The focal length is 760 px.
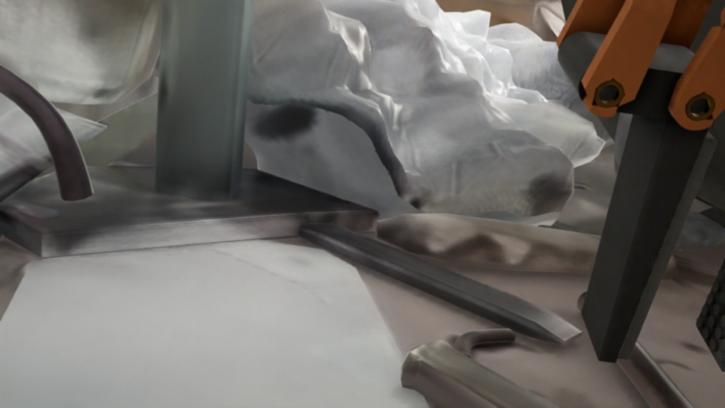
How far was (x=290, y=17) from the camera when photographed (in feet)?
1.028

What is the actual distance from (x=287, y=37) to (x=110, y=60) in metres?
0.072

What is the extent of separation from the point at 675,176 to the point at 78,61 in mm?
205

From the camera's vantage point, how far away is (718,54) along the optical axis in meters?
0.149

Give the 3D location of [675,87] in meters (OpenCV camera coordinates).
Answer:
(0.065, -0.024, 0.157)

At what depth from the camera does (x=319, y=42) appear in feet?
1.004

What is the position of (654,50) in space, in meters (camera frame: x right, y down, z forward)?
(0.058, -0.030, 0.149)

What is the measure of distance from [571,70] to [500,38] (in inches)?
18.39

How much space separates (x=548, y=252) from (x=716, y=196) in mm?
115

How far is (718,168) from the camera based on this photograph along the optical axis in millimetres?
330

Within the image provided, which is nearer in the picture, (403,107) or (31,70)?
(31,70)

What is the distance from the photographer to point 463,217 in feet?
0.979

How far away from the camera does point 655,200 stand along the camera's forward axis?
17.0cm

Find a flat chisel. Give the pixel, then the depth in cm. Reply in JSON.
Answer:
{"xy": [493, 308], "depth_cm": 24.0}

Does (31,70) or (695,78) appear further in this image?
(31,70)

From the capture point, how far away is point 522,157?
300 mm

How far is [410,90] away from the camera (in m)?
0.361

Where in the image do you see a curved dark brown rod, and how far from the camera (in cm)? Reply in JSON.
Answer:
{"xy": [61, 148], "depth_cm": 22.8}

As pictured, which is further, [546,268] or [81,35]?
[546,268]
